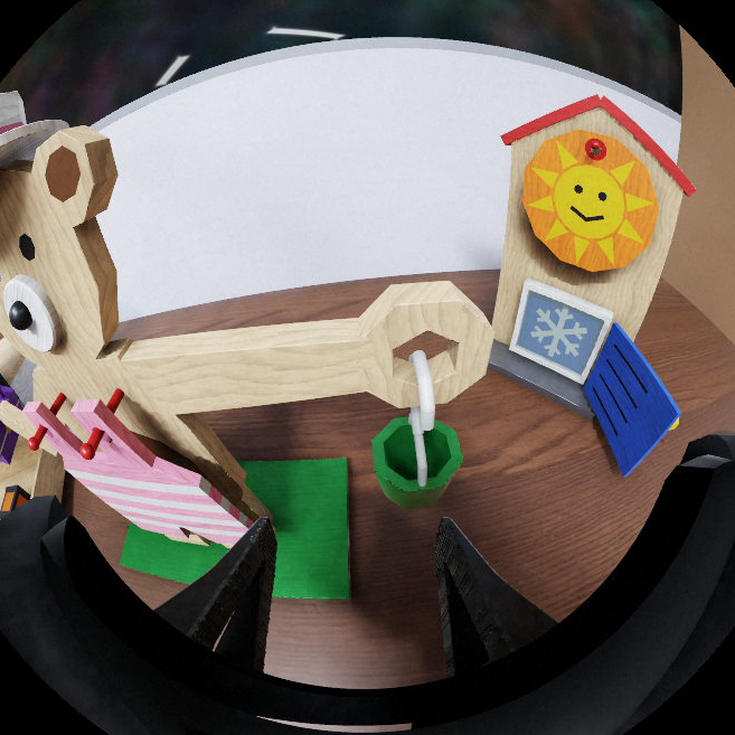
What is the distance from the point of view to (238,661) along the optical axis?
0.208 ft

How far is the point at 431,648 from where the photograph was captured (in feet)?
0.472

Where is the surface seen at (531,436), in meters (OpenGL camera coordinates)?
(0.150, -0.064, -0.257)

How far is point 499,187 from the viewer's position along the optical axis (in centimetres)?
39.9

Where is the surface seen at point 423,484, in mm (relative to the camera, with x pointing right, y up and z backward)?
(24, -52, -130)

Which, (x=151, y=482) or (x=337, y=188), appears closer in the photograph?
(x=151, y=482)

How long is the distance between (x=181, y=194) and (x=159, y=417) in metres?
0.422

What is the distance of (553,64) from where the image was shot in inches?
9.77

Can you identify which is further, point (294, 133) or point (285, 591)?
point (294, 133)

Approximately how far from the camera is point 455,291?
0.287 ft

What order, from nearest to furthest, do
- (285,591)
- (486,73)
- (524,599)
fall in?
(524,599)
(285,591)
(486,73)

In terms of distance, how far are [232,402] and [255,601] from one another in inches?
2.82

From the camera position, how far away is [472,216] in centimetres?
43.2

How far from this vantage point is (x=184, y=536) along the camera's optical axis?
0.173 m

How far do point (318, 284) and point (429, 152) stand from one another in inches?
10.66

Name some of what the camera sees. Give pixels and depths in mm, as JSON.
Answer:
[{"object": "handbag", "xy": [10, 392], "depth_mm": 149}, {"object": "bucket", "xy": [398, 454], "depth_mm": 168}, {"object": "swimsuit", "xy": [167, 501], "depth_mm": 128}, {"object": "sun", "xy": [586, 197], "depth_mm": 173}, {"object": "bear", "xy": [46, 204], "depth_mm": 49}]

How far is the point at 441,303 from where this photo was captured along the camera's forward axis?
84mm

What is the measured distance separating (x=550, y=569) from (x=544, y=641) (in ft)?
0.797
